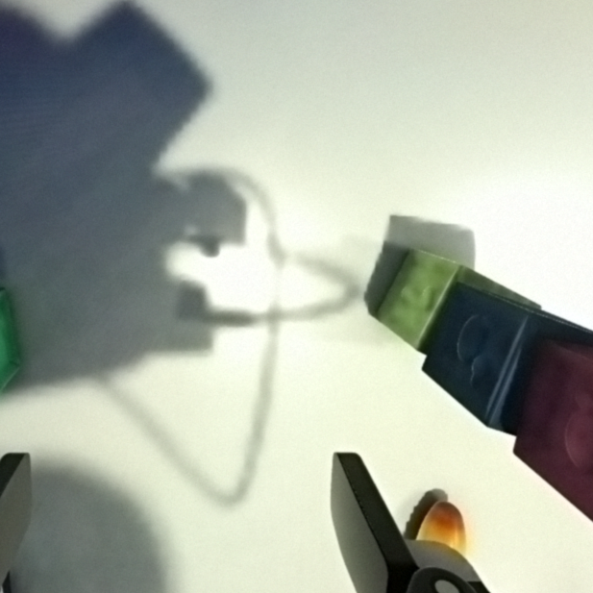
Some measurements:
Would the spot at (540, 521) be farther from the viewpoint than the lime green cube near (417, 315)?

yes

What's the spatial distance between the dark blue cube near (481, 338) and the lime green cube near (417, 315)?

4.8 centimeters

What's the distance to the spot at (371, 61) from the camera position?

Looks like 27.0 centimeters.

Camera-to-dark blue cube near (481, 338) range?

About 24.4 centimeters from the camera.

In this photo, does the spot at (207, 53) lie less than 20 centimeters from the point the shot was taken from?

no

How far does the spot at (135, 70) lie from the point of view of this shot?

Roughly 23.2 centimeters.

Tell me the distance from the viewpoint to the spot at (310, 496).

35.0 centimeters or so.

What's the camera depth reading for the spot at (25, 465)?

Somewhere near 11.8 centimeters.

